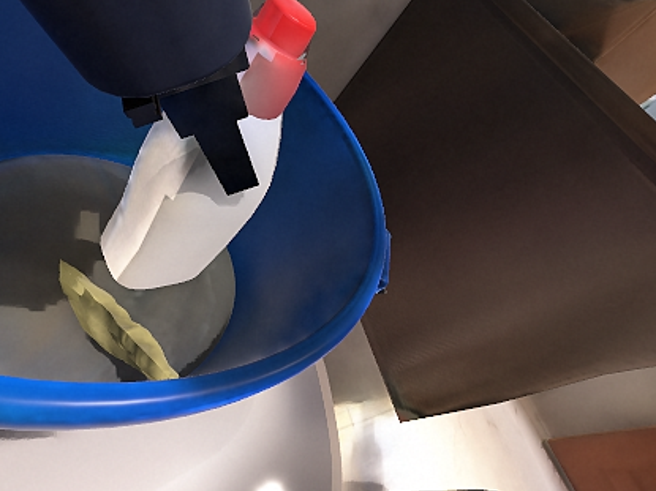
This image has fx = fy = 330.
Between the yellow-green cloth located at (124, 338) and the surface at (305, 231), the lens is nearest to the yellow-green cloth located at (124, 338).
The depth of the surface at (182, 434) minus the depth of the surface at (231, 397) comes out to 19.0 centimetres.
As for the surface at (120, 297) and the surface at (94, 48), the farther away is the surface at (120, 297).
